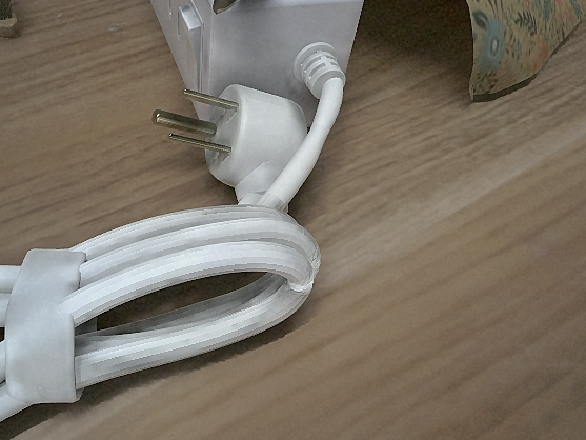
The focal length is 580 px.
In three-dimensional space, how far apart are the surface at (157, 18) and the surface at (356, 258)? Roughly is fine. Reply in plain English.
roughly 14 centimetres
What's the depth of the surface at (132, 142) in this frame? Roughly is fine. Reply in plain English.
Roughly 19 centimetres.
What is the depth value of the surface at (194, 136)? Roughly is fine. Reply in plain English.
It's roughly 20 centimetres from the lens.
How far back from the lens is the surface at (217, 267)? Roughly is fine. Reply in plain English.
It's about 12 centimetres away.
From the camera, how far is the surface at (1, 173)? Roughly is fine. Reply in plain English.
The depth is 17 centimetres.
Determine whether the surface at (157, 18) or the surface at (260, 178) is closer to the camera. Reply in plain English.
That's the surface at (260, 178).
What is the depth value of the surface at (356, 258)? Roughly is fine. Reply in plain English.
It's about 17 centimetres away.
